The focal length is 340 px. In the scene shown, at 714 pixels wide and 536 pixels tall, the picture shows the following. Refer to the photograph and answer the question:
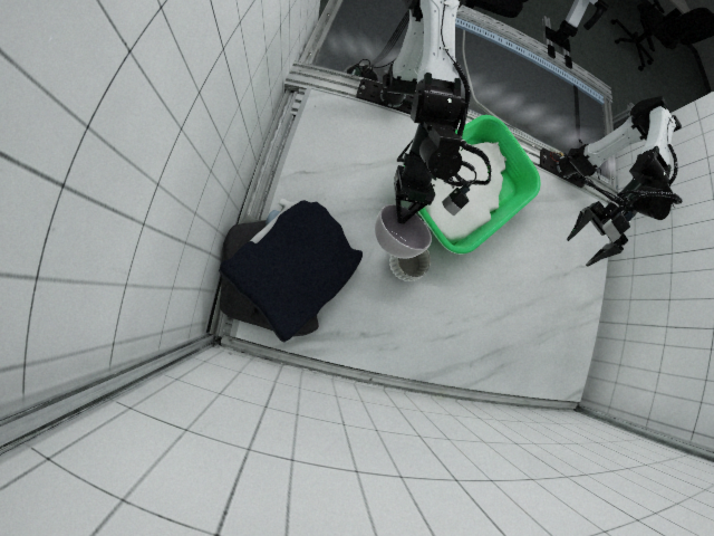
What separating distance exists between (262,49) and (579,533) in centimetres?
90.4

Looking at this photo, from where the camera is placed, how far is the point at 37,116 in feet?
0.47

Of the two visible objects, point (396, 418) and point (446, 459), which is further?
point (396, 418)

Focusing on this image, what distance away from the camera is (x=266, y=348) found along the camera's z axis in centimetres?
79.7

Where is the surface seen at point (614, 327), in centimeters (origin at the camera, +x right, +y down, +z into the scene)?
(86.9, 20.2, 89.5)

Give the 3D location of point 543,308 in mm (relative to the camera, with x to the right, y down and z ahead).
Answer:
(558, 122, 895)

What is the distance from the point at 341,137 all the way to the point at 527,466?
0.85 metres

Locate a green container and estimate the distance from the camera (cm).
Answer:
[518,178], 87.4 cm

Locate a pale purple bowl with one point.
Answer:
(398, 245)

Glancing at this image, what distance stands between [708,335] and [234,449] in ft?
3.52

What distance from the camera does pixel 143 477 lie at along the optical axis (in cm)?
20.9

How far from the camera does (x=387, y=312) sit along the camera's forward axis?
83.1cm

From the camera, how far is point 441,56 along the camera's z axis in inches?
18.59

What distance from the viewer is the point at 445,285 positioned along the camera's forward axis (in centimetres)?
85.6

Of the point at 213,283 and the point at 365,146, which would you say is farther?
the point at 365,146

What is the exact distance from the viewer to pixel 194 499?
0.693ft

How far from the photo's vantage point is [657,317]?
2.354ft

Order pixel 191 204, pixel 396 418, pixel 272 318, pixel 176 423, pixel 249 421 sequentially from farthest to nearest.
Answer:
1. pixel 272 318
2. pixel 396 418
3. pixel 191 204
4. pixel 249 421
5. pixel 176 423

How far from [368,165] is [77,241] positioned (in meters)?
0.72
